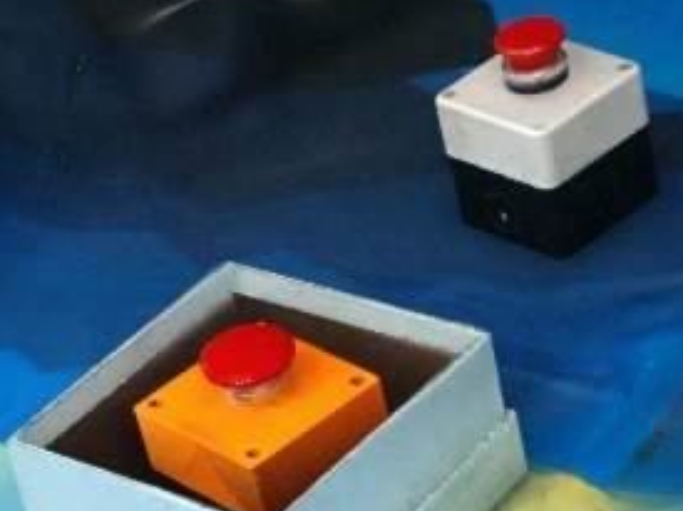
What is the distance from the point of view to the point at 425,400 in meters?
1.419

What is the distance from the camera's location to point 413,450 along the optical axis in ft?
4.658

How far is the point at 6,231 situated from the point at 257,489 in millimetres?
318

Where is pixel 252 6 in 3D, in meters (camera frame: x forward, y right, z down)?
(1.798, -0.046, -0.128)

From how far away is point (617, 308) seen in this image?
1.573 metres

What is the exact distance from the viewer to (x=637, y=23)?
5.875 feet

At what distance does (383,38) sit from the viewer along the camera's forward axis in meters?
1.815

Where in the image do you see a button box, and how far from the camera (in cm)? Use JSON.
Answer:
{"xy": [530, 174], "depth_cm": 159.8}

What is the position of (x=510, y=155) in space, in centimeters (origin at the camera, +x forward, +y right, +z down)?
(160.2, 7.7, -4.6)

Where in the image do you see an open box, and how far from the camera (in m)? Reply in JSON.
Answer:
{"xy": [455, 398], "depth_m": 1.435}

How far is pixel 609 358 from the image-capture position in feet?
5.073

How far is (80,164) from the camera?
173.8cm

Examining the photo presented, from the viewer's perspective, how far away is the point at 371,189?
1.706 metres
